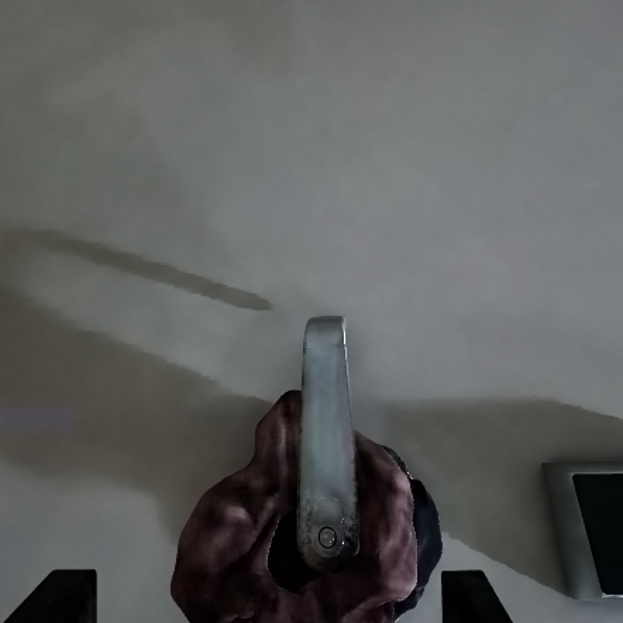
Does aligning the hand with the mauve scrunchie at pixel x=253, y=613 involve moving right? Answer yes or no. No.
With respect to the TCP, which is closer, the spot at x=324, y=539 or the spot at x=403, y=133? The spot at x=324, y=539 sits closer.
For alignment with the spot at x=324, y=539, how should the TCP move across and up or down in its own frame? You'd move 1.3cm right and 3.7cm down.
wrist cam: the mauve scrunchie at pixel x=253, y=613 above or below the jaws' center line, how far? Estimate: 5.2cm down.
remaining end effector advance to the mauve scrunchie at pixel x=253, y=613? 6.4cm along the approach axis.
